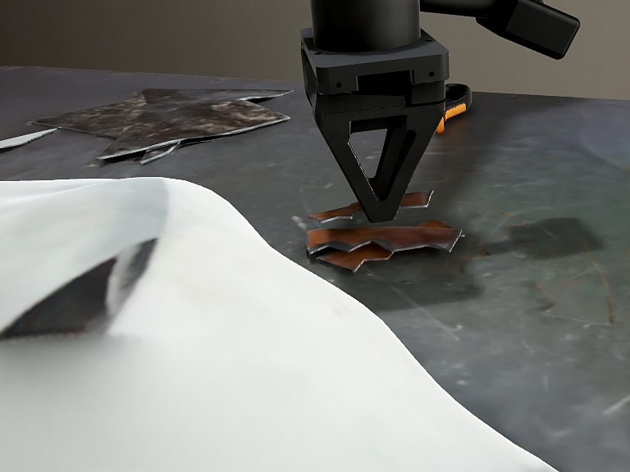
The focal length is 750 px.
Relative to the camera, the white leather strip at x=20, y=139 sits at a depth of 742 mm.
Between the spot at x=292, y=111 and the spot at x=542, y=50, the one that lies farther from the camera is the spot at x=292, y=111.
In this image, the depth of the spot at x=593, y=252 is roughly 417 mm.
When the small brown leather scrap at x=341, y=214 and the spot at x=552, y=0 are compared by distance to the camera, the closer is the small brown leather scrap at x=341, y=214.
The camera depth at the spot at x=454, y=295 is 393 mm.
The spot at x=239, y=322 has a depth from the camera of 234 mm.
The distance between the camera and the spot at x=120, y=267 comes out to 248 mm.
